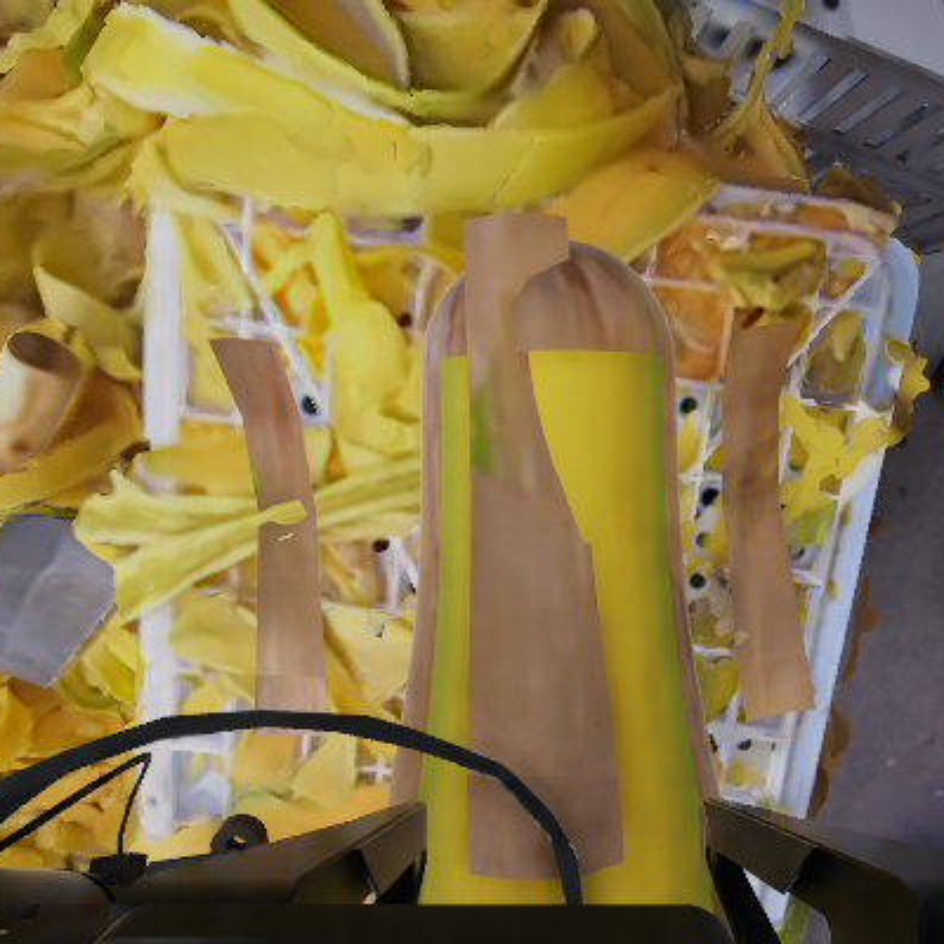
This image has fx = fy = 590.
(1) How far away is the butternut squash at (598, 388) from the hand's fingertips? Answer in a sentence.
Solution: The straight-line distance between the gripper tips and the butternut squash at (598, 388) is 11.9 cm.
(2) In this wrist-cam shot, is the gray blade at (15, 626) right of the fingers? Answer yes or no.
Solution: No.
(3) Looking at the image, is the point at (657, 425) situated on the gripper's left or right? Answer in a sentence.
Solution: To bring the tool in line with the point at (657, 425), nudge it right.
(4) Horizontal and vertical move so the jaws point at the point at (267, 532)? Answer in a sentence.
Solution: The end effector points straight at the point at (267, 532) after shifting 13.1 cm to the left and 6.4 cm up.
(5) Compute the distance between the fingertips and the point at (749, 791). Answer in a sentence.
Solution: The gap between the jaw tips and the point at (749, 791) is about 22.2 cm.
